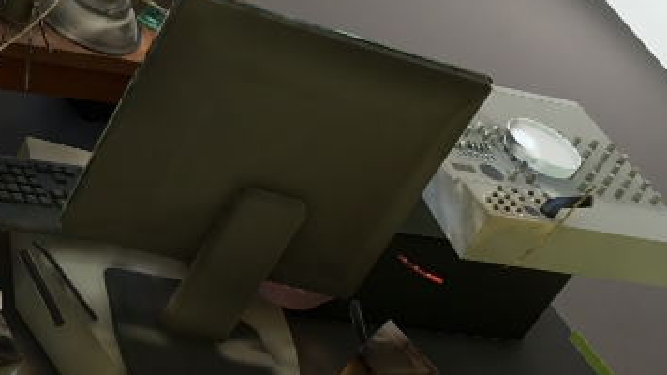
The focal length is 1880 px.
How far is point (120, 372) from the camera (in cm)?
222.0
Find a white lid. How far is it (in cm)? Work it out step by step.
Position in the image: (561, 156)
Opposite edges: (506, 124), (575, 170)
Apparent size = √((575 - 506)² + (170 - 124)²) = 83 px
True size ≈ 11.0 cm
Distance = focal length × true size / apparent size = 1880 × 11.0 / 83 = 249.2 cm
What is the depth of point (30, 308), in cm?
234.1
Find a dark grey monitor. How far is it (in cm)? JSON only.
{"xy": [223, 94], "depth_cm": 210.3}
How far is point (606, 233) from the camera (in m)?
2.442
